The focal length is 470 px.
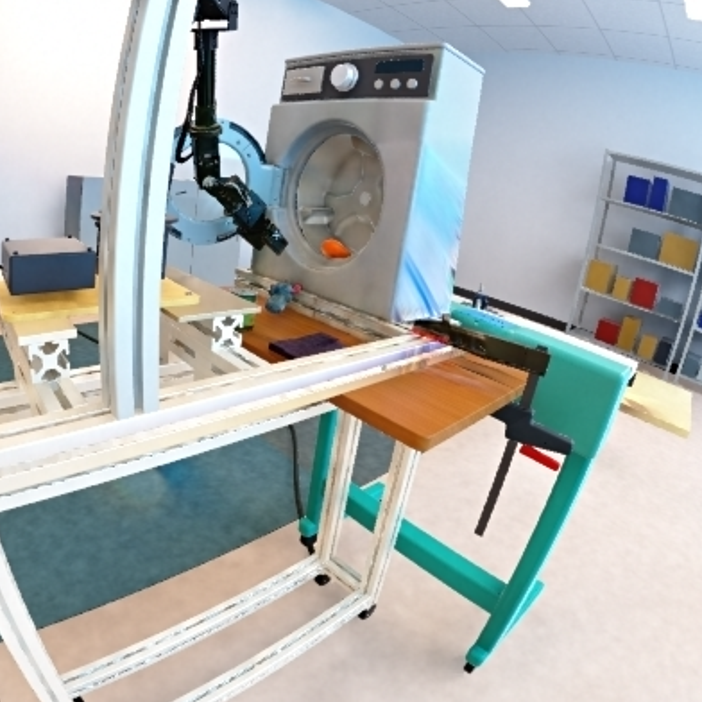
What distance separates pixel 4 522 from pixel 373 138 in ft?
4.478

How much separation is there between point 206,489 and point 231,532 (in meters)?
0.215

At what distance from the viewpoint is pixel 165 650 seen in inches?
29.32

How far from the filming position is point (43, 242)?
1.389ft

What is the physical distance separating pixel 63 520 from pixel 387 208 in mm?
1214

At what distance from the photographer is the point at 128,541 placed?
112.0 cm

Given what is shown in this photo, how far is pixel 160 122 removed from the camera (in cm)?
27.4

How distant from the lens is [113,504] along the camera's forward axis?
49.01 inches

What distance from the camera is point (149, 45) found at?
9.60 inches

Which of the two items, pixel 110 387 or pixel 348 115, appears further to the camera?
pixel 348 115

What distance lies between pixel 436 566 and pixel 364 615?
0.232 meters

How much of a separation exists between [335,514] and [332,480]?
89mm

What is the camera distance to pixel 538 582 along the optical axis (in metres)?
1.085

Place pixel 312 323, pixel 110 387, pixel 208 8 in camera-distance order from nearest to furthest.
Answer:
1. pixel 110 387
2. pixel 208 8
3. pixel 312 323

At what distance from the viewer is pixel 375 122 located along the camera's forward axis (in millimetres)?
654

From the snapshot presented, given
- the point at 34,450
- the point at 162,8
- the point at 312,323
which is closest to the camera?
the point at 162,8

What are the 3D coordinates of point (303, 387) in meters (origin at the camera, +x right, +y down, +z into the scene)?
(-0.051, 0.039, 0.498)

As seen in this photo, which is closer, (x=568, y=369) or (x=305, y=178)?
(x=568, y=369)

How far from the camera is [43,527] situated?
1.069 metres

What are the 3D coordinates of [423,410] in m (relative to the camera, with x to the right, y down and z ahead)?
(0.082, 0.068, 0.526)

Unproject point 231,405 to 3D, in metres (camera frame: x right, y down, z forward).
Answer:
(-0.108, 0.049, 0.414)

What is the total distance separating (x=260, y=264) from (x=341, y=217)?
7.05 inches

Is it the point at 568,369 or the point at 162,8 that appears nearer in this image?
the point at 162,8
